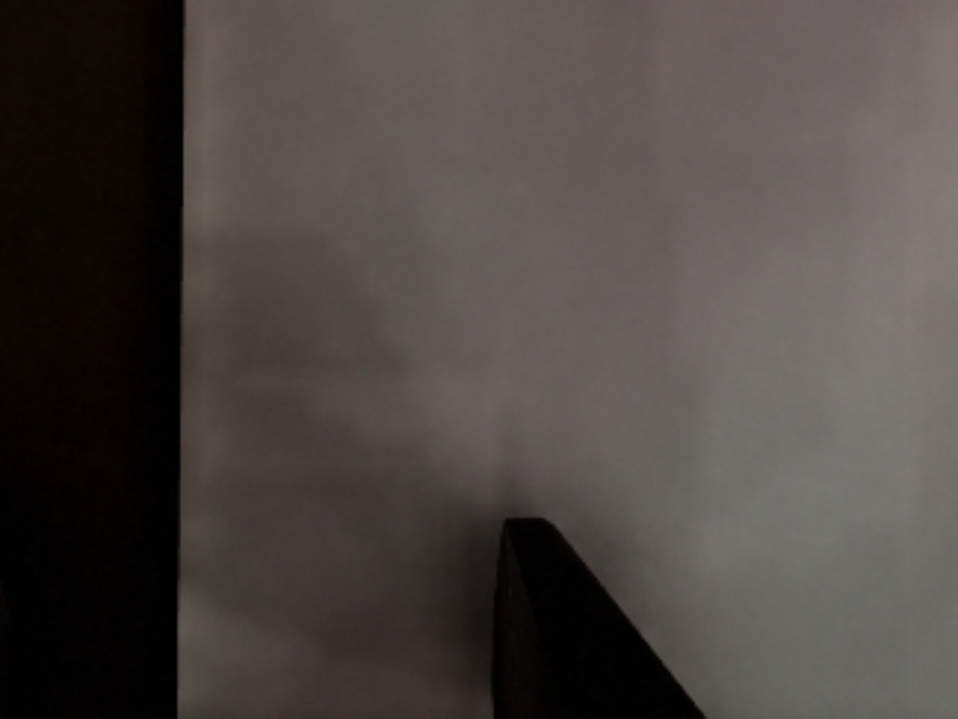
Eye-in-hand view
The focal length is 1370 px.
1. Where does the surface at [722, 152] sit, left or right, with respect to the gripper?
Right
